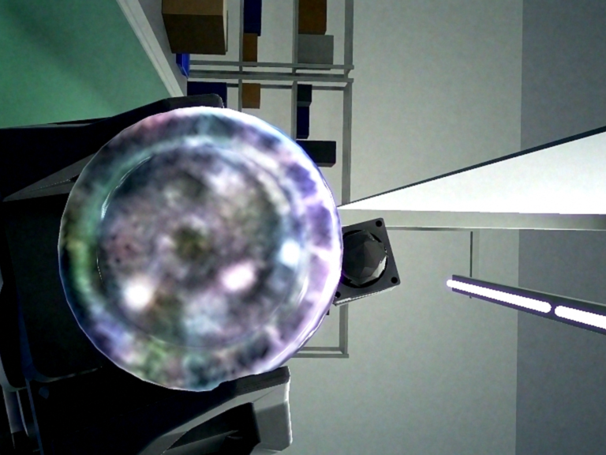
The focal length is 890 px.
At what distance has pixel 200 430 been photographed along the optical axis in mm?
247

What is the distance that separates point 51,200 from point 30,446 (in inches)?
6.82

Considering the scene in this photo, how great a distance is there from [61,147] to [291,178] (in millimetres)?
68

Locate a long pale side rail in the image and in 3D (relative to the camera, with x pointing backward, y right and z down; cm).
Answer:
(132,6), at (-194.5, -37.0, -47.9)

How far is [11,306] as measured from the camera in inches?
10.58

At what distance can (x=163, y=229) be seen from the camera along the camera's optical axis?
0.652 ft

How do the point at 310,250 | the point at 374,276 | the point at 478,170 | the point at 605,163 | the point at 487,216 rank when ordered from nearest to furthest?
the point at 310,250 → the point at 374,276 → the point at 605,163 → the point at 478,170 → the point at 487,216

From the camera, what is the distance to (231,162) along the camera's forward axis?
0.655ft

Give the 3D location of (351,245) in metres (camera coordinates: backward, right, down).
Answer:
(-0.310, 0.017, 0.006)

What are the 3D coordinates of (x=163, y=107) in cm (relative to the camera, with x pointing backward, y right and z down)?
(-20.2, -3.1, -2.7)

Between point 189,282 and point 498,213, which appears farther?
point 498,213

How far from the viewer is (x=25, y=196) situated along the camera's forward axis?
254 millimetres

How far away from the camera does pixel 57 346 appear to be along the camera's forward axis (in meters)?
0.25

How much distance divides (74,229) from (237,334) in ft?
0.14

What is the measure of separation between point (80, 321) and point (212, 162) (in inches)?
1.79

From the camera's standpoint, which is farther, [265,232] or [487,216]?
[487,216]

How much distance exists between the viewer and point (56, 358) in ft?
0.82

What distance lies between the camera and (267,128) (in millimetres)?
200
